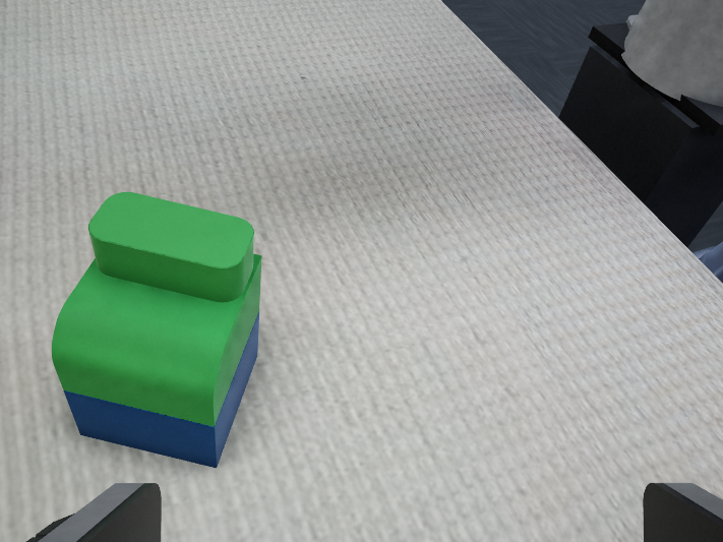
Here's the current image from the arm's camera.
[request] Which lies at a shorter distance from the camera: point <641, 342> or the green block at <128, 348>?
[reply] the green block at <128, 348>
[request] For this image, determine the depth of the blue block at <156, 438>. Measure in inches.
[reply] approx. 10.5 inches
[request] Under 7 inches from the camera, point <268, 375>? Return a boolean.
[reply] false
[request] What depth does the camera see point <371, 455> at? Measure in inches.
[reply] approx. 11.5 inches
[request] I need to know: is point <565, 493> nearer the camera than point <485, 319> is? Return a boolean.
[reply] true
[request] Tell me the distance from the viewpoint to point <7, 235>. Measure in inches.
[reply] approx. 13.8 inches
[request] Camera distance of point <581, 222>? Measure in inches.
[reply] approx. 17.0 inches
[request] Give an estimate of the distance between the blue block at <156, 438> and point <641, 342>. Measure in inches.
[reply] approx. 10.6 inches
